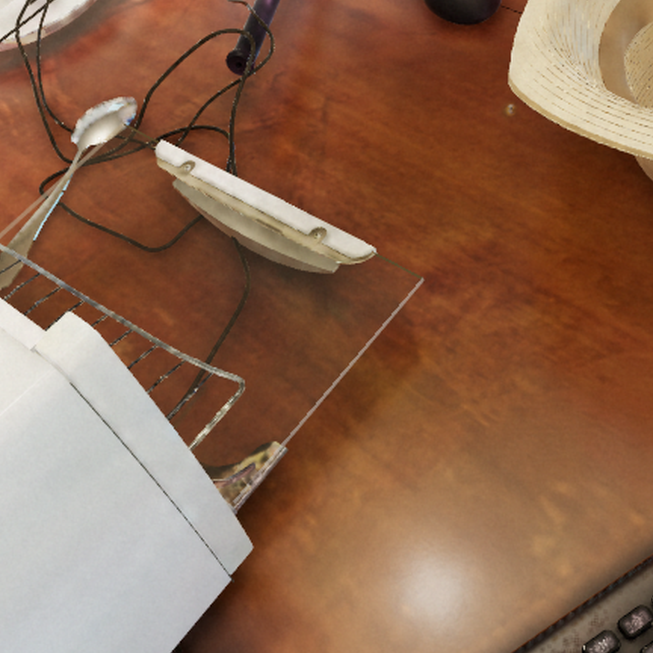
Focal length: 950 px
Distance of the point at (38, 641) from the lens?
A. 37.1 cm
B. 54.9 cm
A.
camera to the point at (80, 573) distance pls
A. 37.2 cm
B. 20.1 cm
C. 10.8 cm
A.
Straight-line distance, the point at (38, 641) to the point at (80, 573)?
A. 5.8 cm
B. 2.8 cm
C. 12.0 cm
D. 1.4 cm
B.
